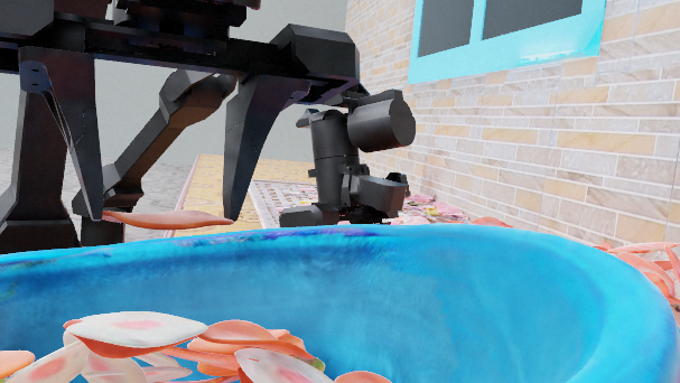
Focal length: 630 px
how far away is the surface at x=372, y=365 from the camera in this shot
Report lengths in metres. Tell me briefly.
Maybe 0.416 meters.
What's the depth to the surface at x=522, y=180 (metres)? Tell me briefly.
1.508 meters or so.
What's the length of the vector from the orange disc at x=239, y=330 to the white disc at x=141, y=328 (metres)? Answer in a sentence.
They're about 0.068 meters apart.
Work out how far the orange chip at x=174, y=217 is from the camera's viewpoint. Report lengths in metres. Answer in a sentence.
It's about 0.294 meters away.
